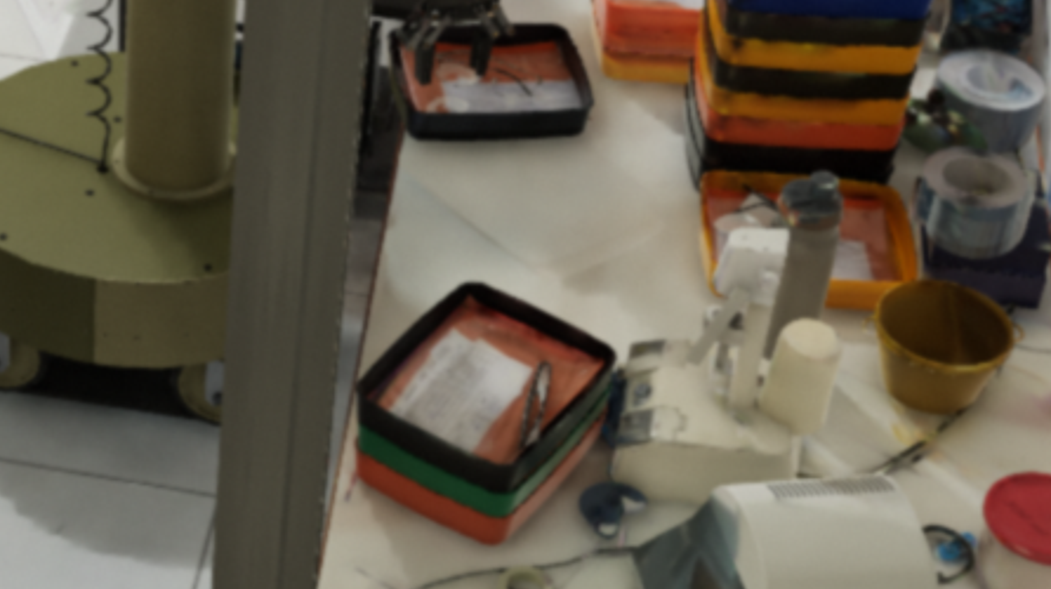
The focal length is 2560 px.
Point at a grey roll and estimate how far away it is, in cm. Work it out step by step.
Position in the image: (1016, 111)
Edge pixels: (956, 49), (1034, 131)
Span in pixels = √((1034 − 956)² + (131 − 49)²) = 113 px
Real span ≈ 13.9 cm
Depth = focal length × real span ÷ span in pixels = 2560 × 13.9 ÷ 113 = 314.9 cm
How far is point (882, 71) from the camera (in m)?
2.797
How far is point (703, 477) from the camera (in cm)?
250.2
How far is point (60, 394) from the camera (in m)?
3.889
